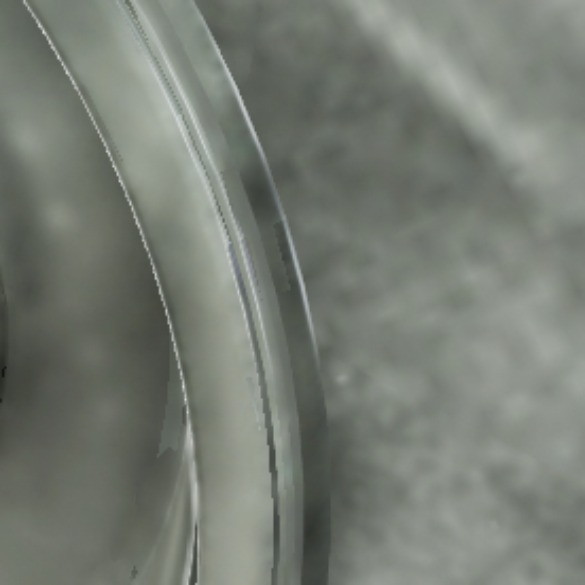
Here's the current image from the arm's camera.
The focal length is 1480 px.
The z-distance from the camera to the point at (255, 524) is 13.1 centimeters.
Between the point at (513, 9) and the point at (102, 312), the one that comes first in depth is the point at (513, 9).
The point at (535, 486) has a depth from the camera of 17.0 centimeters.
The distance from the camera to the point at (386, 244) is 16.5 centimeters.
The point at (5, 545) has a depth from the camera of 19.2 centimeters.
